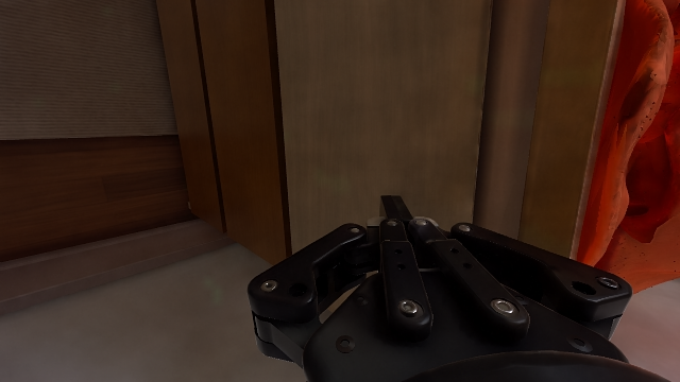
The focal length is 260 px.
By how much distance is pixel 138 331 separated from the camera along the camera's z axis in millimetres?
349

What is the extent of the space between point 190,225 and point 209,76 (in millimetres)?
428

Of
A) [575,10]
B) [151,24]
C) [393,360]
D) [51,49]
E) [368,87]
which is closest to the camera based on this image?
[393,360]

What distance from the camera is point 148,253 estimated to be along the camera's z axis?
0.534 metres

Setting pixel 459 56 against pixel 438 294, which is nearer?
pixel 438 294

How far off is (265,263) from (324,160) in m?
0.356

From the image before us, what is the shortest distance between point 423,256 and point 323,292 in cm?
4.4

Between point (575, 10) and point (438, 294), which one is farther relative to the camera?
point (575, 10)

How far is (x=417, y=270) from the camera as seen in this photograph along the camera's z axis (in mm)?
86

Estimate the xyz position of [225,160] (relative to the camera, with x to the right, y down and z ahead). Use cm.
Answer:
(-19.2, -5.1, 43.7)

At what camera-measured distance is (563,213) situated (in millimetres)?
126

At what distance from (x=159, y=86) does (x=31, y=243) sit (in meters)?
0.406

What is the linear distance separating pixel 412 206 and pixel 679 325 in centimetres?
45.3

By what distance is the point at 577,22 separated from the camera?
112 mm

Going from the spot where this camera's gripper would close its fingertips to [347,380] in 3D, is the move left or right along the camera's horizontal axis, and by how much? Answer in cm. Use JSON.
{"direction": "left", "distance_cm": 3.1}

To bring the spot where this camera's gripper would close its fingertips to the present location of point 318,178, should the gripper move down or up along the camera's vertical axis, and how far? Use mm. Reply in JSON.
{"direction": "up", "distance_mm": 24}

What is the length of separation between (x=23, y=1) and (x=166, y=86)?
9.15 inches

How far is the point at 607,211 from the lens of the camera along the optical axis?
13.2 cm

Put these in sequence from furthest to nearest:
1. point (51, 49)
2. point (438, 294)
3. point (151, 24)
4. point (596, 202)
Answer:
1. point (151, 24)
2. point (51, 49)
3. point (596, 202)
4. point (438, 294)

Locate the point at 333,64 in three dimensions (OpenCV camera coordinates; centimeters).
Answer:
(-0.6, -10.6, 21.8)

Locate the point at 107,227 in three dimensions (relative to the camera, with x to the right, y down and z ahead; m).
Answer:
(-0.523, 0.083, 0.587)

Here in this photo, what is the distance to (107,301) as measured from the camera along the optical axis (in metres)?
0.413

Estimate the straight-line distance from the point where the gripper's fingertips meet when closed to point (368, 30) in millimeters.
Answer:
130

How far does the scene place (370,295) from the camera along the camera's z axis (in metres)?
0.085

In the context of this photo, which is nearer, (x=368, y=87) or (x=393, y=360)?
(x=393, y=360)

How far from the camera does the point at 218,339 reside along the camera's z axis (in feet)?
1.093

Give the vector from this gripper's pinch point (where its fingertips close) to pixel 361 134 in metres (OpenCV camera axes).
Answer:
(-0.015, -0.057, 0.037)
